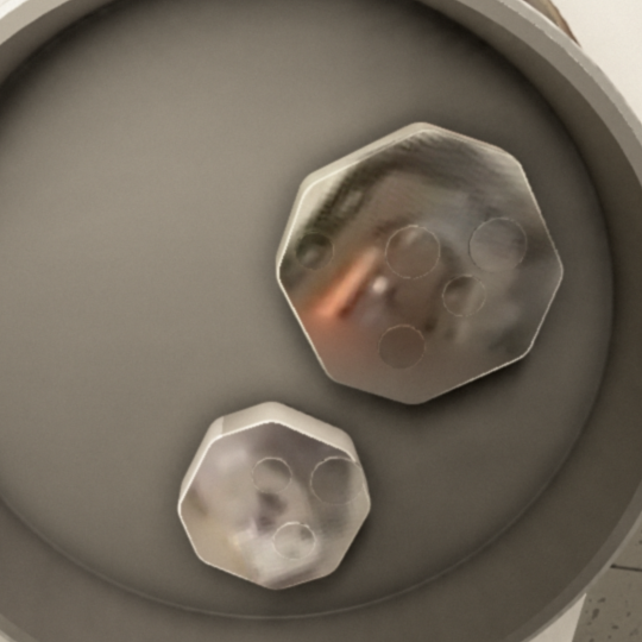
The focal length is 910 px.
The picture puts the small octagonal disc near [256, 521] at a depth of 8 cm.
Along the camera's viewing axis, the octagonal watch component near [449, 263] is 8 cm out.
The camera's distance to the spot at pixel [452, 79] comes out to 8 cm.
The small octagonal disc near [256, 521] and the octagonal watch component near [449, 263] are 3 cm apart.
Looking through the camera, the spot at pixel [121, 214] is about 8 cm away.
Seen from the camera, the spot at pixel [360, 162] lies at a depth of 7 cm.
